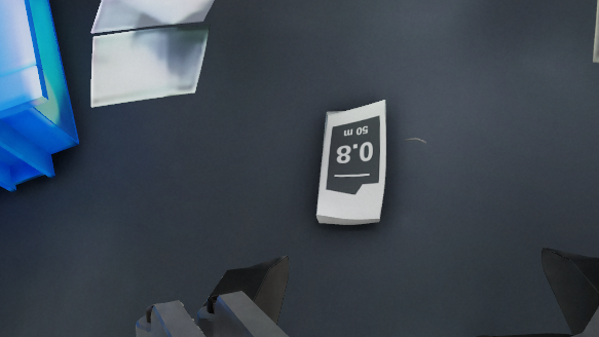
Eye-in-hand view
What's the actual width across the small white box? Measure in millimeters.
30
What's the end-to-end length of the small translucent packet at pixel [140, 67]? Measure in millimeters.
58
Figure out the length of the small white box. Measure in millimeters.
56
